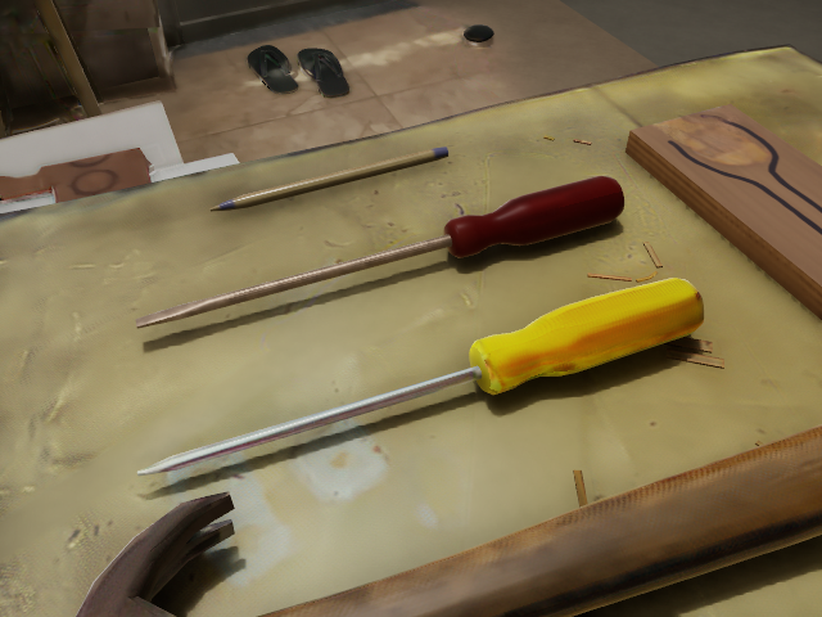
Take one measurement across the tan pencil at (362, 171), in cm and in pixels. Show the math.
Physical size ≈ 13.8 cm
Opposite edges: (210, 210), (448, 150)
Size in the image = √((448 − 210)² + (210 − 150)²) = 245 px
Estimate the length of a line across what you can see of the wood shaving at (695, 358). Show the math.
Physical size ≈ 2.4 cm
Opposite edges: (666, 353), (724, 364)
Size in the image = √((724 − 666)² + (364 − 353)²) = 59 px
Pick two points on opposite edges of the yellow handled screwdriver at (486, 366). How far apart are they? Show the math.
Physical size ≈ 22.0 cm
Opposite edges: (181, 469), (701, 295)
Size in the image = √((701 − 181)² + (469 − 295)²) = 548 px
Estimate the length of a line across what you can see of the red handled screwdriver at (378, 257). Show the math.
Physical size ≈ 24.1 cm
Opposite edges: (135, 320), (623, 194)
Size in the image = √((623 − 135)² + (320 − 194)²) = 504 px
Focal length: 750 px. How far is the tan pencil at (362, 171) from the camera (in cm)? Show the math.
Distance from the camera = focal length × physical size / size in the image = 750 × 13.8 / 245 = 42.2 cm
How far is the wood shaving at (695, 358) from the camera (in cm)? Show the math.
Distance from the camera = focal length × physical size / size in the image = 750 × 2.4 / 59 = 30.5 cm
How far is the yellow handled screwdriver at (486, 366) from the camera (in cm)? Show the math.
Distance from the camera = focal length × physical size / size in the image = 750 × 22.0 / 548 = 30.1 cm
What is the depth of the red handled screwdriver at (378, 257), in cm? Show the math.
Distance from the camera = focal length × physical size / size in the image = 750 × 24.1 / 504 = 35.9 cm
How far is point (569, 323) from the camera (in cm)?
30.4
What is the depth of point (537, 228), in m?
0.367
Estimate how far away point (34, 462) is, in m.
0.291
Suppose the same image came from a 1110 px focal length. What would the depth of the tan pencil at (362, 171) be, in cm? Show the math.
Distance from the camera = focal length × physical size / size in the image = 1110 × 13.8 / 245 = 62.5 cm
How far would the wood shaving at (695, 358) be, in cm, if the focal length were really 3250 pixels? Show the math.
Distance from the camera = focal length × physical size / size in the image = 3250 × 2.4 / 59 = 132.2 cm
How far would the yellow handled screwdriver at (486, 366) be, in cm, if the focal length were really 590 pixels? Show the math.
Distance from the camera = focal length × physical size / size in the image = 590 × 22.0 / 548 = 23.7 cm
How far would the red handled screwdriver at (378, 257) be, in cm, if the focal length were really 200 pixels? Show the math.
Distance from the camera = focal length × physical size / size in the image = 200 × 24.1 / 504 = 9.6 cm
